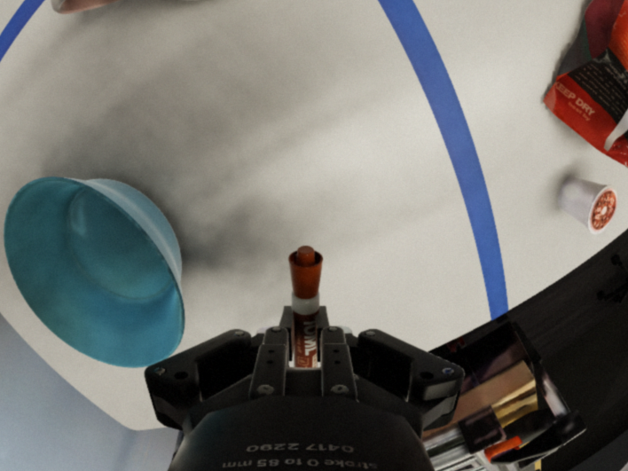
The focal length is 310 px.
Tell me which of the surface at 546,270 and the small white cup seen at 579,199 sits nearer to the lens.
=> The small white cup seen at 579,199.
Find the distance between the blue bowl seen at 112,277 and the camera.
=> 26 centimeters.
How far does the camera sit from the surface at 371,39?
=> 18 centimeters.
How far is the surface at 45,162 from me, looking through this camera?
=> 20 centimeters.
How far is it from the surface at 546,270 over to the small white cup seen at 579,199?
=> 10 centimeters.
